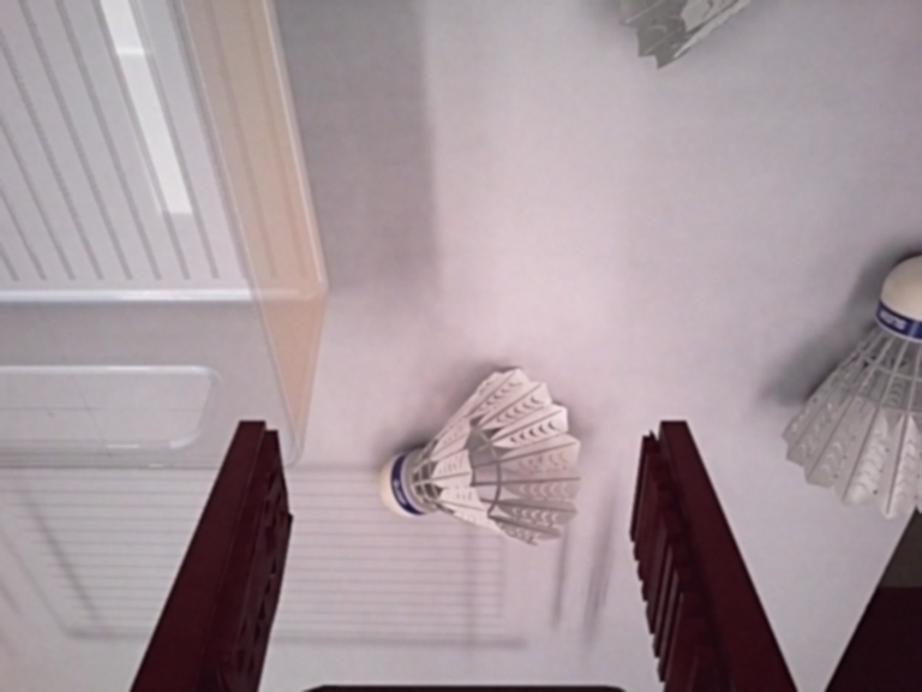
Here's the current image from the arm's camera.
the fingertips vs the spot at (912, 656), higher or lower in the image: Higher.
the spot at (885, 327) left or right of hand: Right.
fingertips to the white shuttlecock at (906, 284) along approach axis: 145 millimetres.
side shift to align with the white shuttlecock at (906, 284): 138 millimetres to the right.
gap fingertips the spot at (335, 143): 167 millimetres.
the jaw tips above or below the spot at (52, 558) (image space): Above.
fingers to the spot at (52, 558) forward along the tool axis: 216 millimetres.
